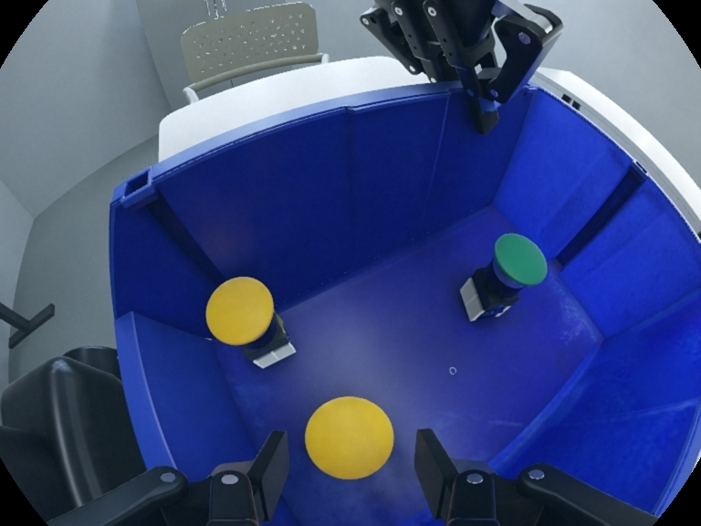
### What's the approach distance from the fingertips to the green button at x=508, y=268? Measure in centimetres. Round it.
Approx. 4 cm.

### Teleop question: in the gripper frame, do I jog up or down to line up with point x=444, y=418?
The gripper should go down.

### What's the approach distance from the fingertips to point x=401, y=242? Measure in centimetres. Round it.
Approx. 13 cm.

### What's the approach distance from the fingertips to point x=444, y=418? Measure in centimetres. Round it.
Approx. 7 cm.

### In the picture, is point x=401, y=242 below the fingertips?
No.

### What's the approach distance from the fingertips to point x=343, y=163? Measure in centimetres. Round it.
Approx. 3 cm.

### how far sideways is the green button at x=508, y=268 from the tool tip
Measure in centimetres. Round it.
Probably 10 cm right.

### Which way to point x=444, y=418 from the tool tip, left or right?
Right, that's it.

